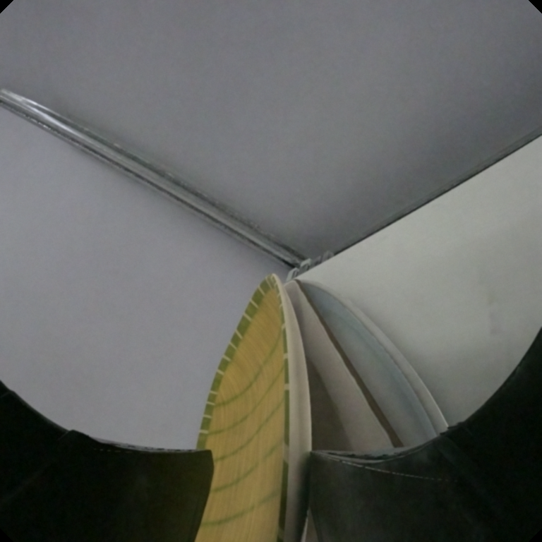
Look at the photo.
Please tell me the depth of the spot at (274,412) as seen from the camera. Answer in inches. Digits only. 5.7
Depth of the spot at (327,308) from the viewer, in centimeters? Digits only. 19.6
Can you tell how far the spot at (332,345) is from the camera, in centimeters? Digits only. 12.5
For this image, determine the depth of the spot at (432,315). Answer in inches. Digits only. 4.9
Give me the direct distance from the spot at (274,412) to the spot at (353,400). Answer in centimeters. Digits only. 6.1
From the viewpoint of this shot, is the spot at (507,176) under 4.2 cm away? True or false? false
